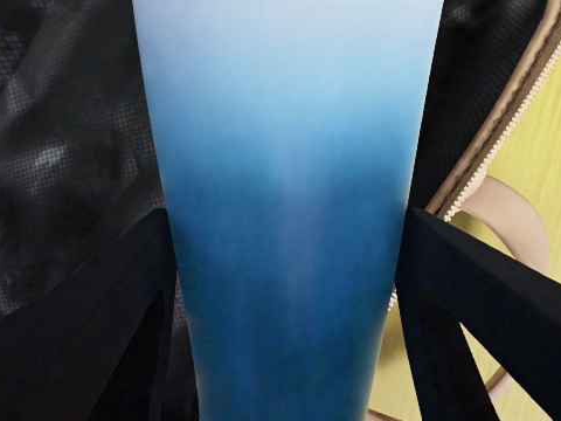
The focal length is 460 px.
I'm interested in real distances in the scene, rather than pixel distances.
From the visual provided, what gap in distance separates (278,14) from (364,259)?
0.133ft

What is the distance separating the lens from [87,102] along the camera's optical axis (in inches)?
9.22

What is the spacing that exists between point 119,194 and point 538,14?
203mm

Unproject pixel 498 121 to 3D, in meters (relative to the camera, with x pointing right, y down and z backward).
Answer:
(0.082, -0.034, -0.179)

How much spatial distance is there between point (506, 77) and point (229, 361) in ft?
0.54

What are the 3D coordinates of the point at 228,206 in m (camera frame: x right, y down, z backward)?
(-0.008, -0.001, -0.071)

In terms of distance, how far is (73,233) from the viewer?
0.24 metres

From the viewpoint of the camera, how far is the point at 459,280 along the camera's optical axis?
0.06m

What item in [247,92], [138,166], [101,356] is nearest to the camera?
[101,356]

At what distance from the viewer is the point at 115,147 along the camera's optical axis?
0.23m

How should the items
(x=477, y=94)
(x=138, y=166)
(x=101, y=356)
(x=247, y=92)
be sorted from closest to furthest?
(x=101, y=356)
(x=247, y=92)
(x=477, y=94)
(x=138, y=166)

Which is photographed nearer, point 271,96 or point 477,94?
point 271,96

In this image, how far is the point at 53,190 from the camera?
0.775 ft

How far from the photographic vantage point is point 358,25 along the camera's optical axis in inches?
2.74

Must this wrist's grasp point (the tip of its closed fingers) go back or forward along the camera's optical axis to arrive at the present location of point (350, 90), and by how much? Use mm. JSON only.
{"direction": "back", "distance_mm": 17}

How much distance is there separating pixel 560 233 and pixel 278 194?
9.06 inches

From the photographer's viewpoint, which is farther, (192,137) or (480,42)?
(480,42)

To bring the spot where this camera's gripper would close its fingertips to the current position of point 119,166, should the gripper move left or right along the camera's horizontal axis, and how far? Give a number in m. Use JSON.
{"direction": "left", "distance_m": 0.086}

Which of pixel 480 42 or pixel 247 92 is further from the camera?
pixel 480 42

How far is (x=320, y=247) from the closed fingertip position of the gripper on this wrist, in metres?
0.01

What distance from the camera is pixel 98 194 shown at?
0.24 m

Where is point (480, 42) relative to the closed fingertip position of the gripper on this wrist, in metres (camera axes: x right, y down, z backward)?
(0.089, -0.080, -0.126)

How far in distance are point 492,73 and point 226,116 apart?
6.46 inches

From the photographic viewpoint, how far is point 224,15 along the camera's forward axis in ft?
0.22

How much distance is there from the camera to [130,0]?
9.07 inches

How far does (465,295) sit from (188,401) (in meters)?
0.22

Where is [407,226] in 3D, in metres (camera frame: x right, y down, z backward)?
(0.023, 0.003, -0.084)
